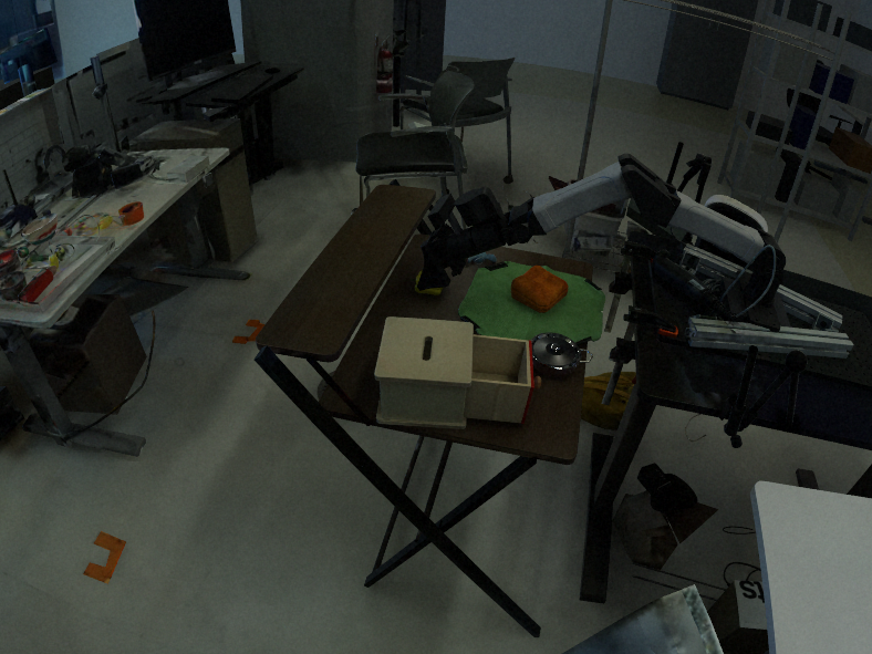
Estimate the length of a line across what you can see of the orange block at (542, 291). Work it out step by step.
Real size ~ 10.1 cm
Opposite edges: (516, 276), (558, 300)
Size in pixels = sqrt((558 - 516)**2 + (300 - 276)**2) = 48 px
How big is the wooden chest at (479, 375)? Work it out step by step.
Real size ~ 27.8 cm
Opposite edges: (375, 369), (540, 380)
Size in pixels = sqrt((540 - 375)**2 + (380 - 369)**2) = 165 px
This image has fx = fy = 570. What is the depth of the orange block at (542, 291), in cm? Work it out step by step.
Distance = focal length * real size / size in pixels = 570 * 10.1 / 48 = 119.9 cm
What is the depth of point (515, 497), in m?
1.70
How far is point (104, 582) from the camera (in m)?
1.36
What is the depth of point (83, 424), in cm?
175.2
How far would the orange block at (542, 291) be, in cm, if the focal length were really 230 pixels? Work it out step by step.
Distance = focal length * real size / size in pixels = 230 * 10.1 / 48 = 48.4 cm
